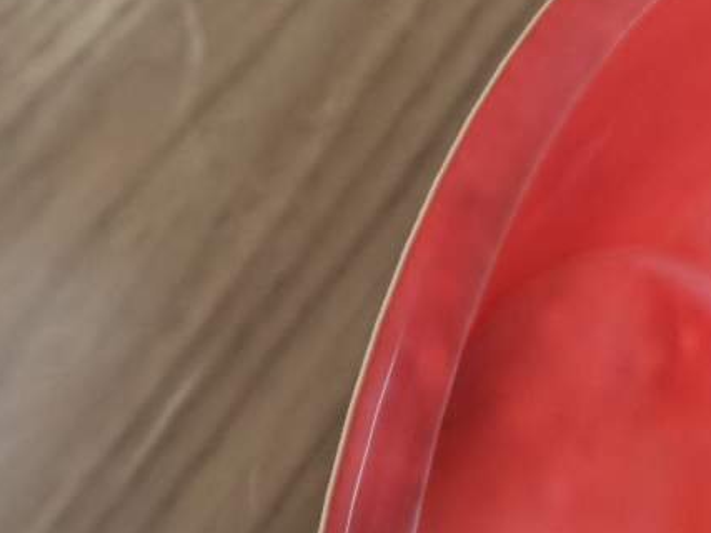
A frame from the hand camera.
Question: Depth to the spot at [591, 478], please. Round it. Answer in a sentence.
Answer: The depth is 13 cm.

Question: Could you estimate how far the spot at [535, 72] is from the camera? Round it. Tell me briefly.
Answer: About 6 cm.

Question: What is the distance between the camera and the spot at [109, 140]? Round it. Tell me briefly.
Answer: 10 cm.

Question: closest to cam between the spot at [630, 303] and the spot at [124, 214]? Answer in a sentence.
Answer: The spot at [124, 214] is closer.

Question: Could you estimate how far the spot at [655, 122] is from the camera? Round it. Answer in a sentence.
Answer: It's 12 cm away.

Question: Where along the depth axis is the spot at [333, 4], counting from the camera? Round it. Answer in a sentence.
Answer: It's about 11 cm away.

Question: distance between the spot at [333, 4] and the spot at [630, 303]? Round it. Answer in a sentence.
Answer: They're about 7 cm apart.

